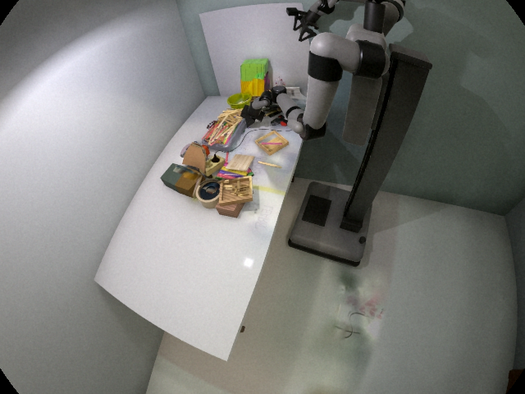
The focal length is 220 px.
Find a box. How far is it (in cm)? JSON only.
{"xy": [179, 174], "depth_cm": 82.7}
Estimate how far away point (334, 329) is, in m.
1.089
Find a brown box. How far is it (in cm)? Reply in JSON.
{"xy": [229, 206], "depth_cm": 72.0}
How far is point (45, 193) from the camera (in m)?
0.440
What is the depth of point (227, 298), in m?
0.599
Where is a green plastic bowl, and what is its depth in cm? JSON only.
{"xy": [235, 97], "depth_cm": 106.9}
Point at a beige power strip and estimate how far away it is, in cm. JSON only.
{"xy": [212, 167], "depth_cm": 82.5}
